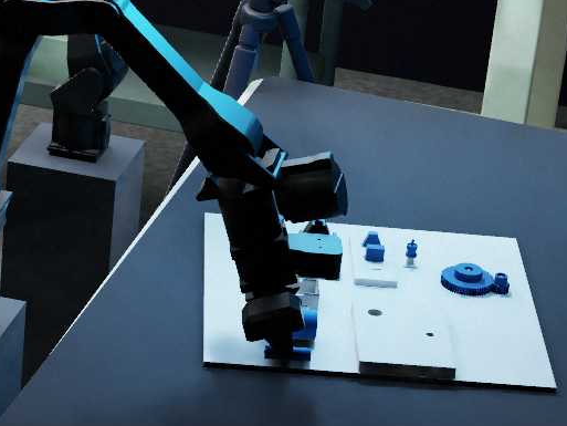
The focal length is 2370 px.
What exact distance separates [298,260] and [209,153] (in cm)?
15.5

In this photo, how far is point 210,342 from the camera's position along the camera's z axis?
2.572 meters

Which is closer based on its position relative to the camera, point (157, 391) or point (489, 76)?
point (157, 391)

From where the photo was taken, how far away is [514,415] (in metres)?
2.505

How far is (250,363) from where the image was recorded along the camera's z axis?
99.90 inches

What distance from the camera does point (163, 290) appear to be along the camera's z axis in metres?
2.692

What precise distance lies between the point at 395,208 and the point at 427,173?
13.2cm

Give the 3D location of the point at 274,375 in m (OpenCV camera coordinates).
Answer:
(-0.009, 0.174, 2.533)

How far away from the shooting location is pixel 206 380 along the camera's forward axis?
250.9 centimetres

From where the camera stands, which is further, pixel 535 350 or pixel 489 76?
pixel 489 76

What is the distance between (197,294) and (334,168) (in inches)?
12.66

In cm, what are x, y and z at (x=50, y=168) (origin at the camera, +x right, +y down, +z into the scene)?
(-29.0, -5.5, 297.4)

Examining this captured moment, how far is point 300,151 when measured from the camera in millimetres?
3105

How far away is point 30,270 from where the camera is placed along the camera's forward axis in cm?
303.6

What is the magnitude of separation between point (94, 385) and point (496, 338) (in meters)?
0.472

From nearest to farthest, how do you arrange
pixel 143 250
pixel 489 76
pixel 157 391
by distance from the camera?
pixel 157 391 → pixel 143 250 → pixel 489 76

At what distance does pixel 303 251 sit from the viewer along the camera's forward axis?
2.474m
